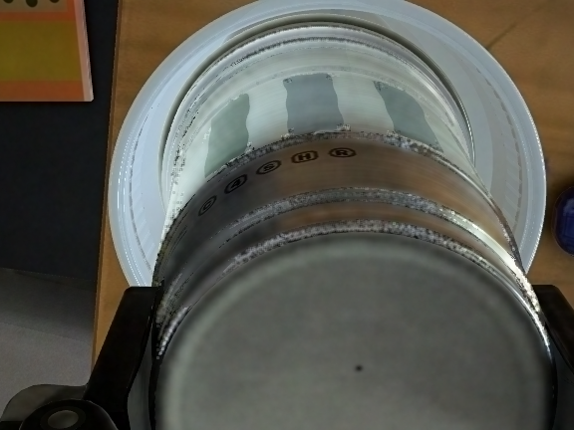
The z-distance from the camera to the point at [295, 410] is 13 centimetres.
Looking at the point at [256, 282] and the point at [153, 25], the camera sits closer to the point at [256, 282].
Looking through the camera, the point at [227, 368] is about 12 centimetres away.
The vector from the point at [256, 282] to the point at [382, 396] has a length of 3 centimetres.
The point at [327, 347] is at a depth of 12 centimetres.
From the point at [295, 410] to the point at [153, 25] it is 24 centimetres.
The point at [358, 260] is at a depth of 12 centimetres.
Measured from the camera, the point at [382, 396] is 13 centimetres away.
